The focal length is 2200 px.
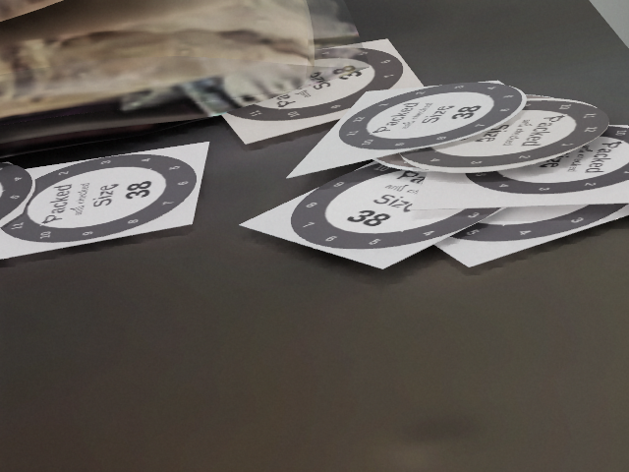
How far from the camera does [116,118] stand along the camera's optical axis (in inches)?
23.35

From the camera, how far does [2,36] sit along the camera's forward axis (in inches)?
23.88

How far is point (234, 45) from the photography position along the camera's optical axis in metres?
0.61

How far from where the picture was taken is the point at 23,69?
0.60 m

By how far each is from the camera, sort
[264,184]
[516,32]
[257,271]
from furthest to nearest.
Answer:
[516,32] → [264,184] → [257,271]

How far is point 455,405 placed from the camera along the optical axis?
1.439 feet

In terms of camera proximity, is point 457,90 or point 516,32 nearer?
point 457,90

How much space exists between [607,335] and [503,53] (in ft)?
0.57

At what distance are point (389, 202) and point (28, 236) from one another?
0.09 meters

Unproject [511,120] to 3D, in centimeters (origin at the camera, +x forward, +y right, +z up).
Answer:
(54.9, 4.9, 2.9)

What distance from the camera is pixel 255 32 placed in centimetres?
62.0

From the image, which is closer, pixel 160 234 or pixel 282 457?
pixel 282 457

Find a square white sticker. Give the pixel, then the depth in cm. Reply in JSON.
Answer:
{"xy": [376, 126], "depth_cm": 56.2}

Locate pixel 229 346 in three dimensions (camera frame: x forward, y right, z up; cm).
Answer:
(47.9, -1.8, -2.4)

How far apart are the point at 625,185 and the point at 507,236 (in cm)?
3.1

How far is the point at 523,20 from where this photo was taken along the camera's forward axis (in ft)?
2.08

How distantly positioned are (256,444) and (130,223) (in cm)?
11.8

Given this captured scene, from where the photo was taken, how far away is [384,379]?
454mm
